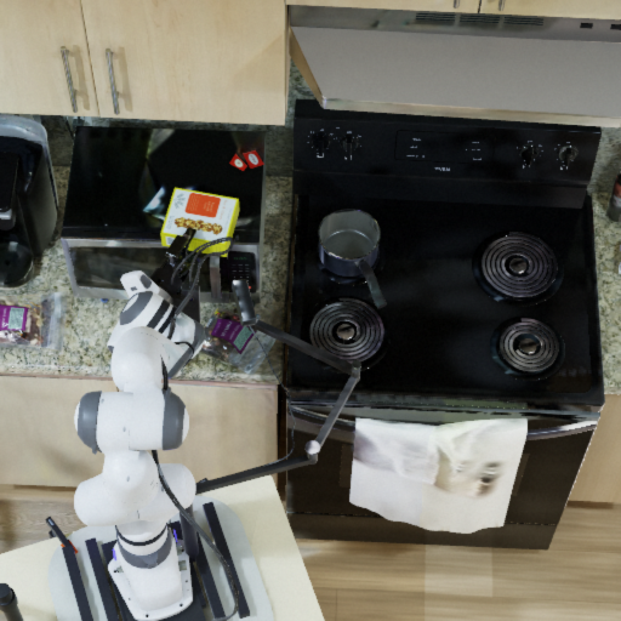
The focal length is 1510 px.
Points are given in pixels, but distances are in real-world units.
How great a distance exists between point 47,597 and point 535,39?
5.437ft

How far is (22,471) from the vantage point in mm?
4208

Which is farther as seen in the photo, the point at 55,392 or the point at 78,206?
the point at 55,392

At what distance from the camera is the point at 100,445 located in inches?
114.23

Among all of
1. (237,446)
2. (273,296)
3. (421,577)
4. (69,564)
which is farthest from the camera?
(421,577)

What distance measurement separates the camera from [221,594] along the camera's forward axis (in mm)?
3465

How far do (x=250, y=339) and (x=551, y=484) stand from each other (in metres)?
0.90

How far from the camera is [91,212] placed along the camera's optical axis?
11.619 ft

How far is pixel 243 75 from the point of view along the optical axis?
3.18 metres

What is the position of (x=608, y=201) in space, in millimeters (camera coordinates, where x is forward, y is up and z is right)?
(3947, 284, 778)

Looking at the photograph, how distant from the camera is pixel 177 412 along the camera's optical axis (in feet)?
9.48

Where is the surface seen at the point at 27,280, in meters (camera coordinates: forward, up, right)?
(3.774, 0.074, -0.707)

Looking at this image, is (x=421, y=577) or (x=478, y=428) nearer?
(x=478, y=428)

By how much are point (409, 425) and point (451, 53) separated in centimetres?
96.5

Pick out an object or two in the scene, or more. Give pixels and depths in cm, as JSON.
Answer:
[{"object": "dark pot", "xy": [351, 252], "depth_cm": 375.5}, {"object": "white towel", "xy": [457, 497], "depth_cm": 378.5}, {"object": "plastic bag", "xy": [28, 320], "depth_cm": 367.3}]

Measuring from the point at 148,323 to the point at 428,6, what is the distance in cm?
88.6

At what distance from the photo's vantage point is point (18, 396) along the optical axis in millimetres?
3841

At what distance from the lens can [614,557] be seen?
171.49 inches
